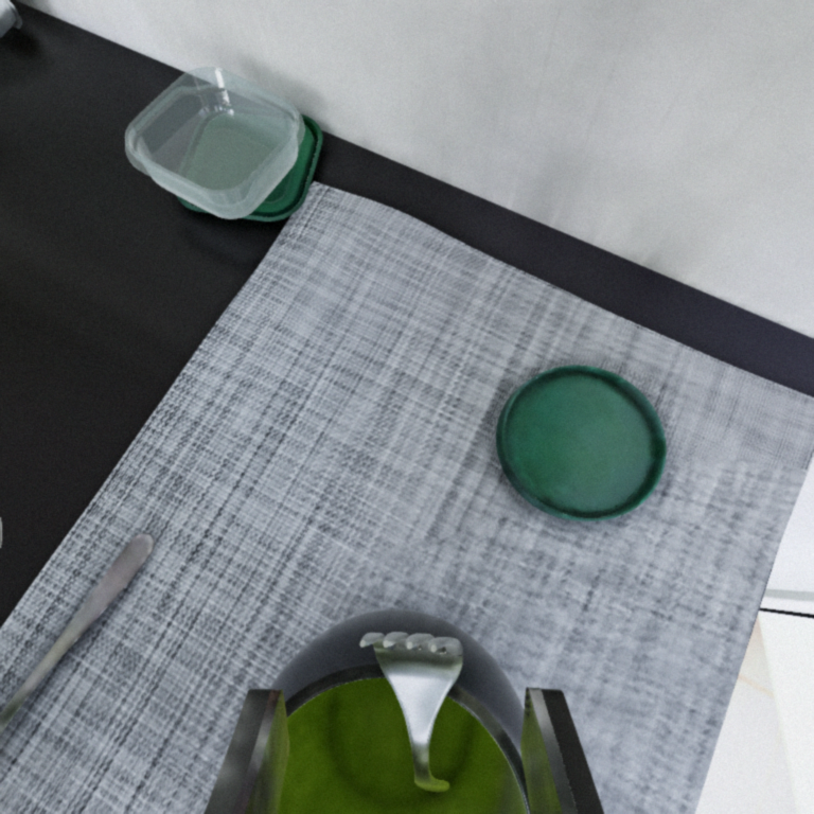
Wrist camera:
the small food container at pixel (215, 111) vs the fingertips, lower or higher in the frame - higher
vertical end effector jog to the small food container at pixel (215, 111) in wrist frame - up: 16.9 cm
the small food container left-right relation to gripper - left
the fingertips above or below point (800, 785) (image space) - above
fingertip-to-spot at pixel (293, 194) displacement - left: 7.4 cm / up: 11.6 cm / forward: 27.0 cm
